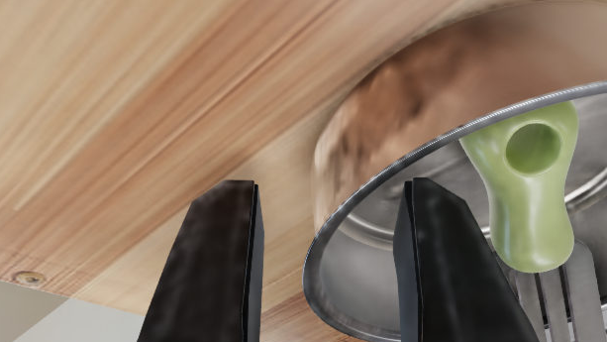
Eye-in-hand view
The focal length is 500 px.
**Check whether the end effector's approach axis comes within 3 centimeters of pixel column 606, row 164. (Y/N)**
N

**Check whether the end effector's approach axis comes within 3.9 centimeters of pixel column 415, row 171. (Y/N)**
Y

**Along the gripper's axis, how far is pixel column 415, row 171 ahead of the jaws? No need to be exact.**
2 centimeters more.

